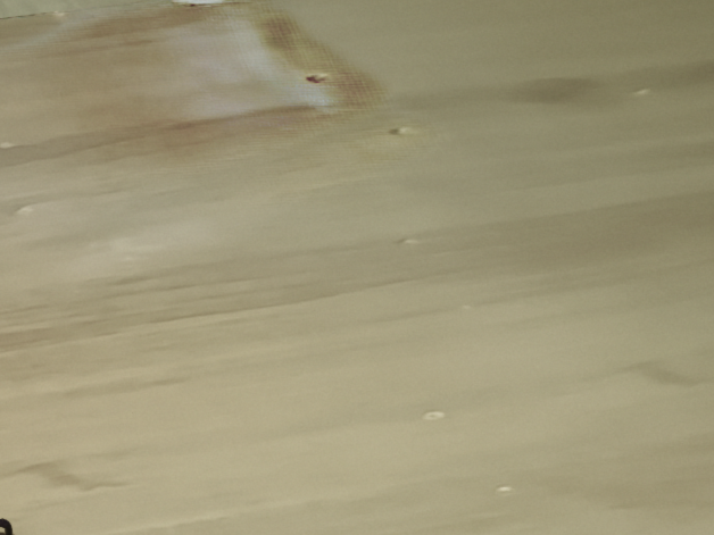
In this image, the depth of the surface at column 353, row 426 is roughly 5.7ft.
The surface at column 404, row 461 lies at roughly 5.7ft from the camera.
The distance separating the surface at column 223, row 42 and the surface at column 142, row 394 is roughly 0.9ft.
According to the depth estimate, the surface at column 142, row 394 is 5.8ft from the camera.
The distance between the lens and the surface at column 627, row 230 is 6.2ft.
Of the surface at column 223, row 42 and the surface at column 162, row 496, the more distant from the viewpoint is the surface at column 223, row 42.
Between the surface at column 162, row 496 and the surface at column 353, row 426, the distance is 0.3ft.
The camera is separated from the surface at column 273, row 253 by 6.1ft.
